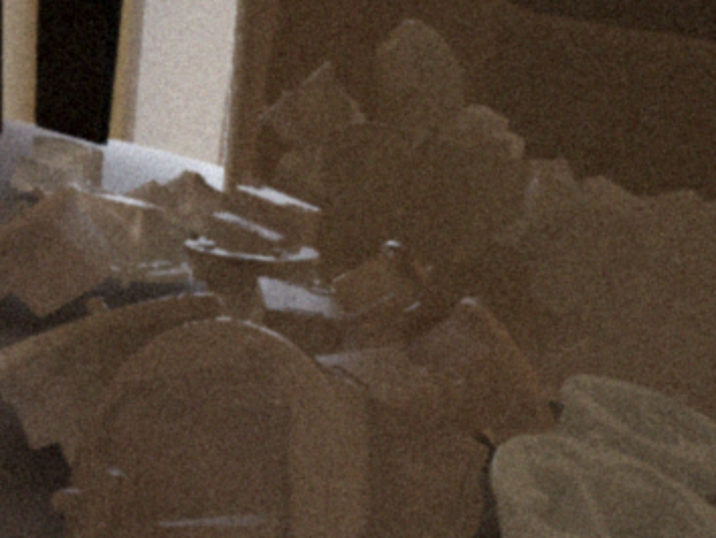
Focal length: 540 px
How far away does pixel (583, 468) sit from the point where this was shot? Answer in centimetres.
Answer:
Pixel (583, 468) sits about 6.4 centimeters away.
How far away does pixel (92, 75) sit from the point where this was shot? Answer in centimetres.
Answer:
Pixel (92, 75) sits about 21.1 centimeters away.
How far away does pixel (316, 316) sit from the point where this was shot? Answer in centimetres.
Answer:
Pixel (316, 316) sits about 8.7 centimeters away.
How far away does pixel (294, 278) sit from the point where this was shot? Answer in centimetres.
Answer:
Pixel (294, 278) sits about 12.5 centimeters away.
